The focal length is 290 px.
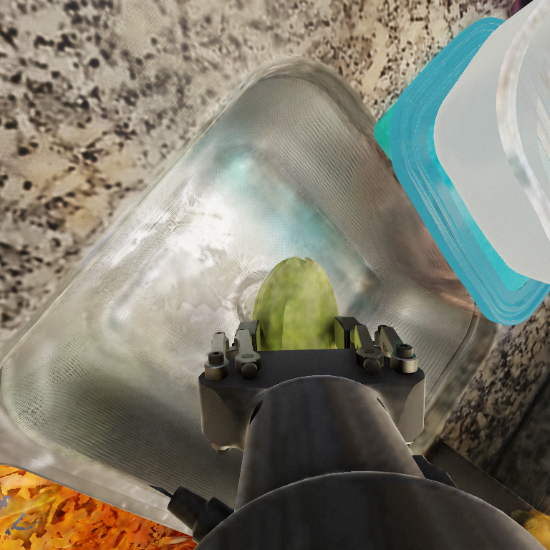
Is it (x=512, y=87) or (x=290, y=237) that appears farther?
(x=290, y=237)

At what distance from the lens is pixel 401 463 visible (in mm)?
60

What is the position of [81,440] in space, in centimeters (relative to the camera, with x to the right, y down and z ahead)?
(-14.3, 12.2, 21.1)

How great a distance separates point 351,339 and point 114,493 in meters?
0.208

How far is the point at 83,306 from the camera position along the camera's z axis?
0.291 m

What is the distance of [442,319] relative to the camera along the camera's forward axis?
0.343 metres

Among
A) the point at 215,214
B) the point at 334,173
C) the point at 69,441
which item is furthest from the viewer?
the point at 215,214

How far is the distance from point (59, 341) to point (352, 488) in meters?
0.292

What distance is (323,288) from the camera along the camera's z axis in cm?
20.3

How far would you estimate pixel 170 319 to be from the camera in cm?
34.6

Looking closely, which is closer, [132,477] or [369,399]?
[369,399]

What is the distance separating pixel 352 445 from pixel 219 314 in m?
0.319

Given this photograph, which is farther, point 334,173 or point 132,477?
point 334,173

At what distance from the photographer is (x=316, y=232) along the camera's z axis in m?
0.394

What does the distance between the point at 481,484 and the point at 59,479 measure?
1.086 ft

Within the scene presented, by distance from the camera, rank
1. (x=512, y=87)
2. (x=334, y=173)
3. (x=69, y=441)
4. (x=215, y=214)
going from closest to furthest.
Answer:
(x=512, y=87) < (x=69, y=441) < (x=334, y=173) < (x=215, y=214)

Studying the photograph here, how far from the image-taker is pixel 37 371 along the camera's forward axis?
0.701ft

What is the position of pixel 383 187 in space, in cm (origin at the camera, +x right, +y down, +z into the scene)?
(10.4, -8.3, 27.5)

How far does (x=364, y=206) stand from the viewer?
318mm

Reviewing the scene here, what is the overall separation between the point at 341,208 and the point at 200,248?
0.588 feet

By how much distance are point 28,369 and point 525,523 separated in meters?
0.378

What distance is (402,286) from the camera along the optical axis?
1.312ft

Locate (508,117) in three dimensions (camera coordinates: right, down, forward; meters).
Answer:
(0.124, -0.084, 0.152)
